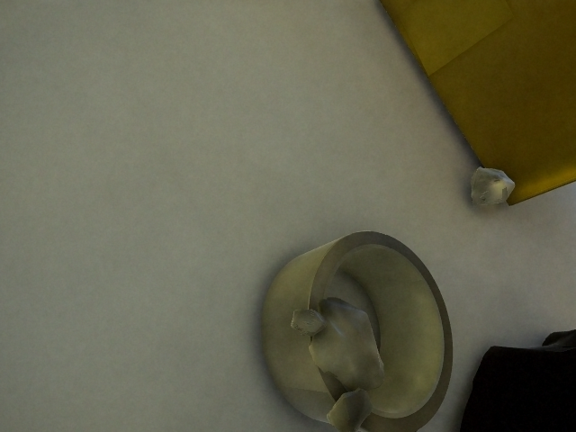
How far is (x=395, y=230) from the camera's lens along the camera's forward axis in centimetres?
26.6

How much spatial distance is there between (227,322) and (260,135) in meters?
0.12

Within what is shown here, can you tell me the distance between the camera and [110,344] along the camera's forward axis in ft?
0.48

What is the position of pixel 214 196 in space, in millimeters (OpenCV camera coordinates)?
(-42, -11, 196)

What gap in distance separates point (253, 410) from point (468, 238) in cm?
24.4

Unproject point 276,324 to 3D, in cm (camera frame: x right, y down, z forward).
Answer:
(-0.6, 5.3, 16.9)

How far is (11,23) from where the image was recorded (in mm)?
170

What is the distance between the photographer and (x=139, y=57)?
0.20 metres

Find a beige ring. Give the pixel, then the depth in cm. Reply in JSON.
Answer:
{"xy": [331, 333], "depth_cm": 14.7}

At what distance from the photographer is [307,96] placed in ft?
0.87

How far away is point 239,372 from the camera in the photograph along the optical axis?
17.2 centimetres

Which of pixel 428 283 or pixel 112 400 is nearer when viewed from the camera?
pixel 112 400

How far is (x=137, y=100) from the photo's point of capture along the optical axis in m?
0.19

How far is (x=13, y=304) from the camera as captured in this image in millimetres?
136

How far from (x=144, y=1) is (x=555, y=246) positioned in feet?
1.55

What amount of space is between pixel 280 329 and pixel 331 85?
0.21 m

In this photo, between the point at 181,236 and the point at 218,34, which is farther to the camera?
the point at 218,34

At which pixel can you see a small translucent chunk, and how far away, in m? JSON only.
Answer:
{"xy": [485, 182], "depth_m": 0.315}

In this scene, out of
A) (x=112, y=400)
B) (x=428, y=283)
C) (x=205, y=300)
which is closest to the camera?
(x=112, y=400)
